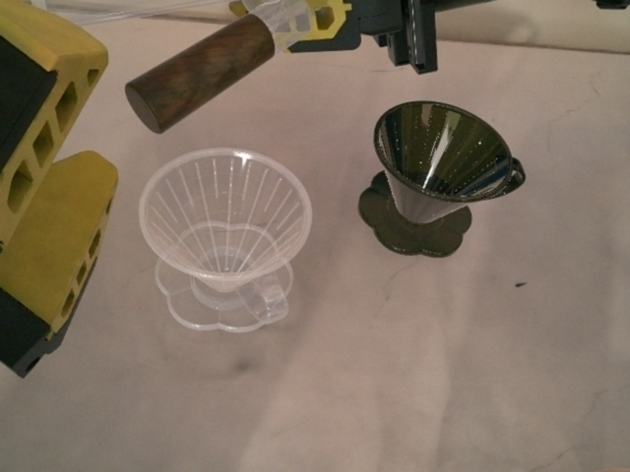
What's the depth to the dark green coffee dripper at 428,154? The dark green coffee dripper at 428,154 sits about 0.456 m away.
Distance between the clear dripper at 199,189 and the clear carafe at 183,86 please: Roughly 0.172 m.
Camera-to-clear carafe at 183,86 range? Maybe 0.208 m.
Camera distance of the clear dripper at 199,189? Around 0.375 m.
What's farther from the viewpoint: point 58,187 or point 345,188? Point 345,188, I'd say.
